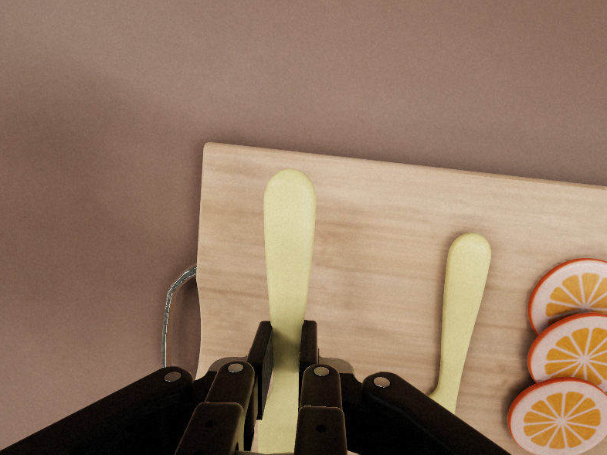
Is the toy knife near (x=465, y=300) on the left or right of the gripper as seen in the photo?
Right.
Up-down offset from the TCP line to the toy knife near (x=465, y=300), per the wrist camera, in cm?
0.7 cm up.
Tell me the distance from the viewpoint to the toy knife near (x=465, y=300). Answer in cm.
19.1 cm.
